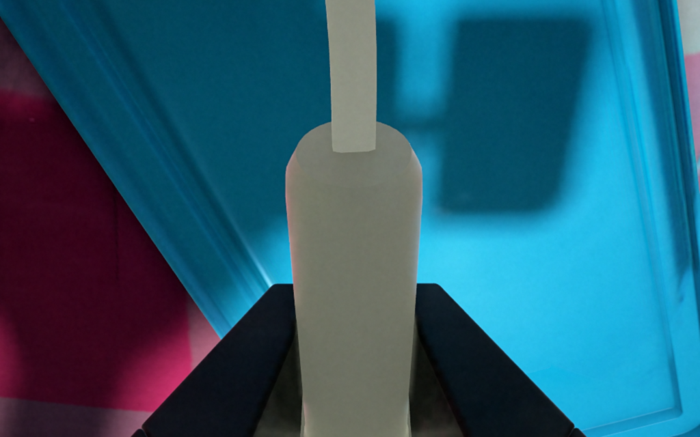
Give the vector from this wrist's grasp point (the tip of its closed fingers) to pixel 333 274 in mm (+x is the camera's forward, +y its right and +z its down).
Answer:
(-28, -1, -8)

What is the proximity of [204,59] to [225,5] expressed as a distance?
0.058 feet

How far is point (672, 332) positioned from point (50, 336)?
24.0 centimetres

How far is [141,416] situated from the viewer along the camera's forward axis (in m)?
0.304

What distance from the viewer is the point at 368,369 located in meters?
0.083

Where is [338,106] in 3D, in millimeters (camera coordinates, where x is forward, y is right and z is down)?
(67, -1, -11)

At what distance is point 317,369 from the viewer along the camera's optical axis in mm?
86

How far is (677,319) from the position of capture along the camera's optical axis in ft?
0.881

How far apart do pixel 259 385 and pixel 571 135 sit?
0.178 m

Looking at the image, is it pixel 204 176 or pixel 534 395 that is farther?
pixel 204 176

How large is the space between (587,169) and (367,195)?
18.3cm

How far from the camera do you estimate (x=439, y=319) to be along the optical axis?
8.6cm

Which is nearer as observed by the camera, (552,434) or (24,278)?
(552,434)

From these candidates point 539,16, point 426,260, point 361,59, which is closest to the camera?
point 361,59

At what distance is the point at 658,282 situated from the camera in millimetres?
260

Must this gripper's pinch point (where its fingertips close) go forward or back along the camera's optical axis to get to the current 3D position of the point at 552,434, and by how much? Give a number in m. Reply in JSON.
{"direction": "back", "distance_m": 0.036}

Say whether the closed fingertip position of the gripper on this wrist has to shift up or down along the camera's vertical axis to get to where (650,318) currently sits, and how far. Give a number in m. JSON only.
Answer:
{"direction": "down", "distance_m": 0.025}

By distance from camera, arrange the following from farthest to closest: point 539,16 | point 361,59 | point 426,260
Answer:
point 426,260 → point 539,16 → point 361,59

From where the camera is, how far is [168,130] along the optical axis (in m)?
0.220

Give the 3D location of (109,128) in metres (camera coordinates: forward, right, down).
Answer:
(0.215, -0.073, -0.027)

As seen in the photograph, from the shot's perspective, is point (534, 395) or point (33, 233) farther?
point (33, 233)

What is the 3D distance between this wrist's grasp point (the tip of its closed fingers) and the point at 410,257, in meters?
0.028

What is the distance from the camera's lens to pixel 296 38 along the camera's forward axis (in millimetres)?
204

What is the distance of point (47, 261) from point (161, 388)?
0.074 metres

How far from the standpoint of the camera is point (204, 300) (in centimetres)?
24.9

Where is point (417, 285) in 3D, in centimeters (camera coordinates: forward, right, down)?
(9.5, 0.9, 0.9)

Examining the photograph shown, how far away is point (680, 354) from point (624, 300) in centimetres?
3.7
